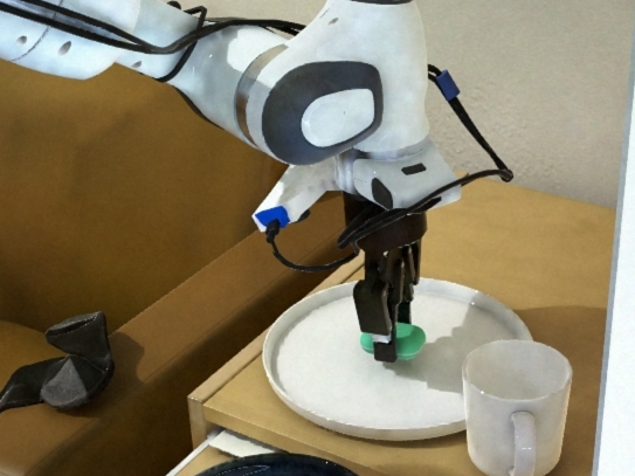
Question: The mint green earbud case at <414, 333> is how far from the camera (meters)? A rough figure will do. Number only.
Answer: 1.3

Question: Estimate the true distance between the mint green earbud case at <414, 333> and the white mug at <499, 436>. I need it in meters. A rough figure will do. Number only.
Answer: 0.2

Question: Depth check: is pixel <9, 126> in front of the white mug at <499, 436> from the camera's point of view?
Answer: no

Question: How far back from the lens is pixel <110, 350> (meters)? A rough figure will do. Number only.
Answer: 1.4

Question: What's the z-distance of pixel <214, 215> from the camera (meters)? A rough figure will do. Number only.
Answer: 1.8

